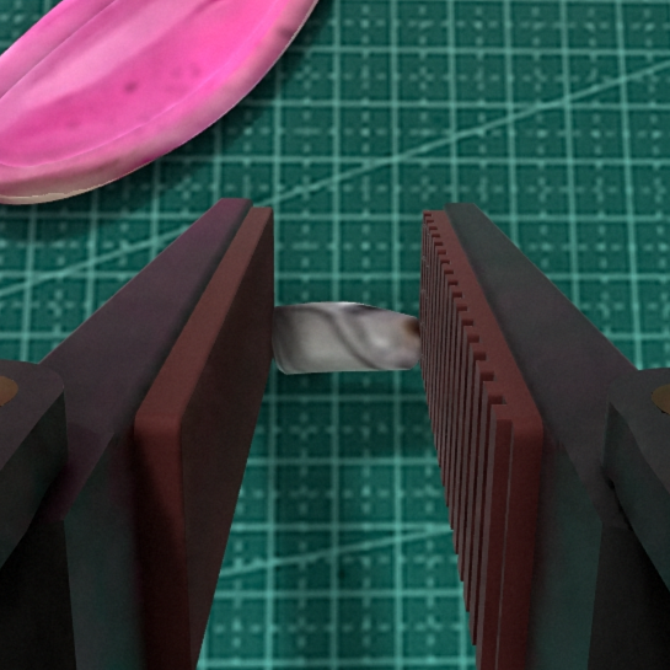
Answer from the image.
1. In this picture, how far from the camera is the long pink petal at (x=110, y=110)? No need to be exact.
14 centimeters
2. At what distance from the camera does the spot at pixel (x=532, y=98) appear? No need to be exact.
15 centimeters
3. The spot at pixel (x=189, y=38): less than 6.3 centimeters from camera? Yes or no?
no
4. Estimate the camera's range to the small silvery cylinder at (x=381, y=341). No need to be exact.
12 centimeters
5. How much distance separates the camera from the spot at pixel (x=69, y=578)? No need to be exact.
5 centimeters
